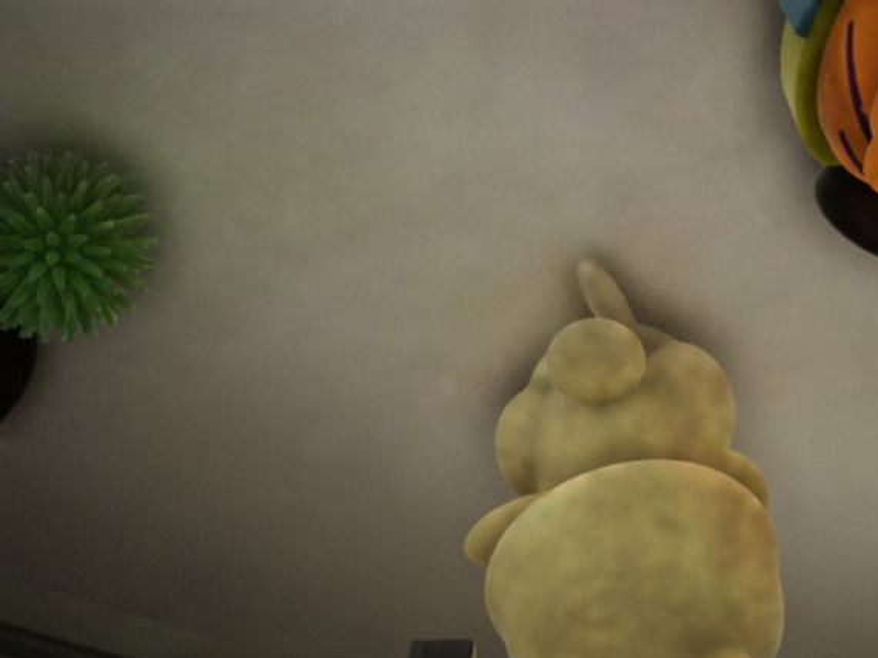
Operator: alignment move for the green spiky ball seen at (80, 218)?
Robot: 12.1 centimetres left, 4.8 centimetres up.
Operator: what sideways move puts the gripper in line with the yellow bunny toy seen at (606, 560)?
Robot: 1.8 centimetres left.
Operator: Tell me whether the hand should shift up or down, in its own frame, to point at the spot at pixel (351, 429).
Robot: Down.
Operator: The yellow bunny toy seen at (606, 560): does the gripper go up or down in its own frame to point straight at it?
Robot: Down.
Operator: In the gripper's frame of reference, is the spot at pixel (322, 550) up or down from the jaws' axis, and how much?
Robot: 4.9 centimetres down.
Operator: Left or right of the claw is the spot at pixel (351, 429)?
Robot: Left.
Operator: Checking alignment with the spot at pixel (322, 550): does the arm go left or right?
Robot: Left.
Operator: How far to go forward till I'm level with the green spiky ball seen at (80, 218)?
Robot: About 11.2 centimetres.
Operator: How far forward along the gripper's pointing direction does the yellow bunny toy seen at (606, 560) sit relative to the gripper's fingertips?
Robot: About 7.6 centimetres.
